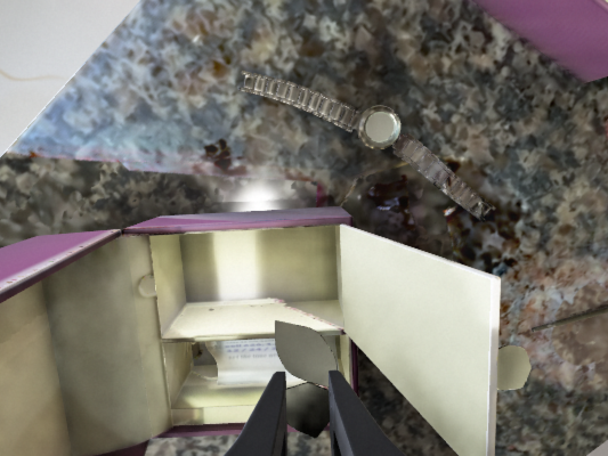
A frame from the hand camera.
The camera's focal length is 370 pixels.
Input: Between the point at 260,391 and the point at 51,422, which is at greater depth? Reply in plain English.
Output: Between the point at 260,391 and the point at 51,422, the more distant from the lens is the point at 260,391.
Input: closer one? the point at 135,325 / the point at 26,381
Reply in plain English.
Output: Comparing the point at 135,325 and the point at 26,381, the smaller distance from the camera belongs to the point at 26,381.
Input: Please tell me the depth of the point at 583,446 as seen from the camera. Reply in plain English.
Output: Relative to the camera, the point at 583,446 sits at a depth of 246 millimeters.
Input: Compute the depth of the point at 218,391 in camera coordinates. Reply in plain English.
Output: The distance between the camera and the point at 218,391 comes out to 202 millimeters.
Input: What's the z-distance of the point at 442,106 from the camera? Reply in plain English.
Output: From the lens, the point at 442,106 is about 210 millimeters away.
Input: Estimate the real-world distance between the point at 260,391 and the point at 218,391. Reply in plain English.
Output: The actual distance between the point at 260,391 and the point at 218,391 is close to 24 millimeters.
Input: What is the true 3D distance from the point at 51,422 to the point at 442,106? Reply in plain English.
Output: A string stretched from the point at 51,422 to the point at 442,106 would measure 247 millimeters.
